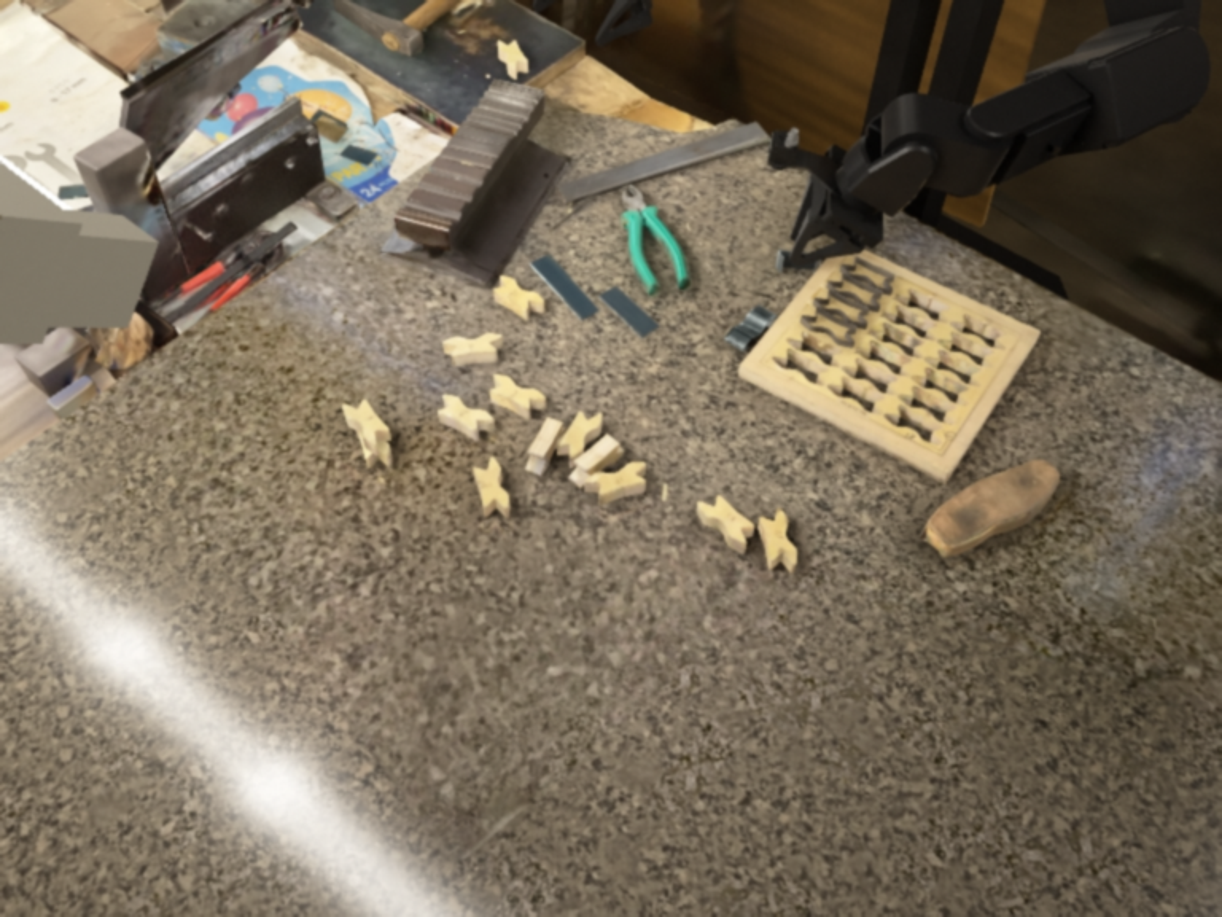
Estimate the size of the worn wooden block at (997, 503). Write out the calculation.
Actual size ≈ 13.9 cm
Edges: (921, 538), (1059, 476)
Size in pixels = √((1059 - 921)² + (538 - 476)²) = 151 px
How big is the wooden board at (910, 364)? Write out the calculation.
Actual size ≈ 22.8 cm
Edges: (790, 302), (994, 408)
Size in pixels = √((994 - 790)² + (408 - 302)²) = 230 px
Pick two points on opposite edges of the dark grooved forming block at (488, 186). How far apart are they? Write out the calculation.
Actual size ≈ 11.9 cm
Edges: (439, 156), (531, 214)
Size in pixels = √((531 - 439)² + (214 - 156)²) = 109 px
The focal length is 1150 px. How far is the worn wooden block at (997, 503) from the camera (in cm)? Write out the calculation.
Depth = focal length × actual size / size in pixels = 1150 × 13.9 / 151 = 105.9 cm
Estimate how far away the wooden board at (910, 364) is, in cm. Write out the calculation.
Depth = focal length × actual size / size in pixels = 1150 × 22.8 / 230 = 114.0 cm
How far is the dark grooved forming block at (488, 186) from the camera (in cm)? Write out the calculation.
Depth = focal length × actual size / size in pixels = 1150 × 11.9 / 109 = 125.6 cm
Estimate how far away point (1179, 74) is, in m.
1.138
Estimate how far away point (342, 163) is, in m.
1.373
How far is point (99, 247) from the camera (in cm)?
40.3
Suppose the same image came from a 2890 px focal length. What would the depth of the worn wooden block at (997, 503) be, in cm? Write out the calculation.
Depth = focal length × actual size / size in pixels = 2890 × 13.9 / 151 = 266.0 cm
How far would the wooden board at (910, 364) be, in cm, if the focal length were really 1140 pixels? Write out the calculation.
Depth = focal length × actual size / size in pixels = 1140 × 22.8 / 230 = 113.0 cm
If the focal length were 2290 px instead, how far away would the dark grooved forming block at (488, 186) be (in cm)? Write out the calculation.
Depth = focal length × actual size / size in pixels = 2290 × 11.9 / 109 = 250.0 cm
